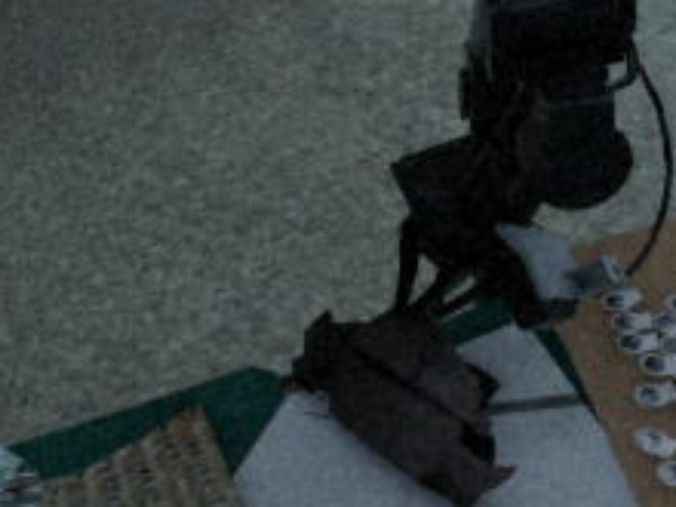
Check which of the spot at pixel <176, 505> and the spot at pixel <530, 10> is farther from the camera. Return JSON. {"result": "spot at pixel <176, 505>"}
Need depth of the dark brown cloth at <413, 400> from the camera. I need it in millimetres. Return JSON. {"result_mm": 727}
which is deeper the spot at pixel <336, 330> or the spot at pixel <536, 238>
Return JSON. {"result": "spot at pixel <336, 330>"}
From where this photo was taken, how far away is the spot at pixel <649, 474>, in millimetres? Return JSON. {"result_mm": 736}
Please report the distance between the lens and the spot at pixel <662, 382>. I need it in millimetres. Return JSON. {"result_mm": 789}
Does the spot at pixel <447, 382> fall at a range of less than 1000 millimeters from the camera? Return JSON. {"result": true}
